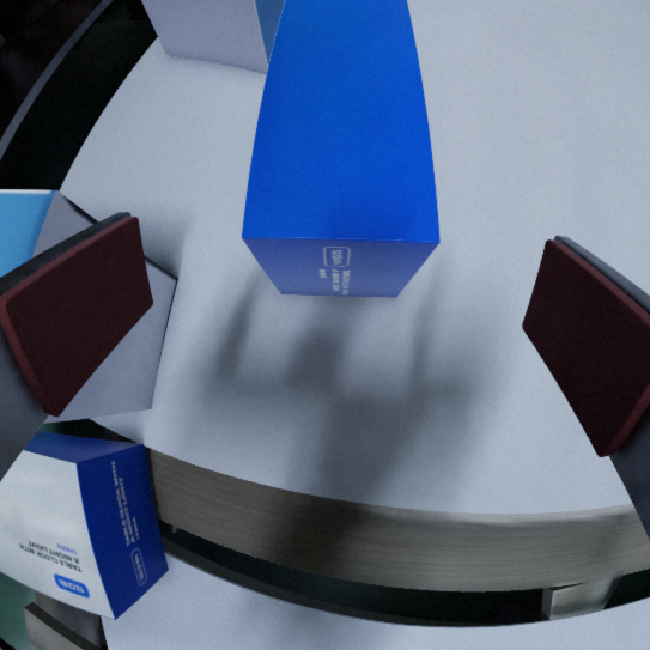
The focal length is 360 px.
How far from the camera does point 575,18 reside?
25.0 cm

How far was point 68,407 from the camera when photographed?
12.8cm

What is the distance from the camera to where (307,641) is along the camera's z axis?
0.188m

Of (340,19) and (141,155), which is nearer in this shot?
(340,19)

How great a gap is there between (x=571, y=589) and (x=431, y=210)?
31.3 cm

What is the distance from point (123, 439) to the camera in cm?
21.3

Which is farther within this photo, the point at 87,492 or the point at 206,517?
the point at 206,517

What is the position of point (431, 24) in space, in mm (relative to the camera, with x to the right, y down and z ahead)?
(104, -288, 246)

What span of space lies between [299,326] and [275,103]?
0.126m

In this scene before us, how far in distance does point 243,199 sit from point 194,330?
0.093 m

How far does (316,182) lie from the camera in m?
0.123

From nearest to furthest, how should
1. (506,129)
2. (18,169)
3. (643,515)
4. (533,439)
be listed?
(643,515) → (533,439) → (506,129) → (18,169)

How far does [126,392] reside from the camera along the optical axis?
176mm

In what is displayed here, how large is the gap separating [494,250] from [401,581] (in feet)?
0.762

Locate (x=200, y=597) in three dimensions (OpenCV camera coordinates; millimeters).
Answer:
(-88, 198, 194)

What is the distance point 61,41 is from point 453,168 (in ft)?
1.225

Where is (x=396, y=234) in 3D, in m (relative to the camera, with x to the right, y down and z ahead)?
(0.025, -0.031, 0.120)

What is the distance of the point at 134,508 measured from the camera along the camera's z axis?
17.9 cm

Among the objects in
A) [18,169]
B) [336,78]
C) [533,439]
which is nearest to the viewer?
[336,78]

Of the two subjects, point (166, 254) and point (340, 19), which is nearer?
point (340, 19)

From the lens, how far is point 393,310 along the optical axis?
0.699 feet

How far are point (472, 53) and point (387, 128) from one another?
0.233m

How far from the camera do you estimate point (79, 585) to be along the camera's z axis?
0.128 meters
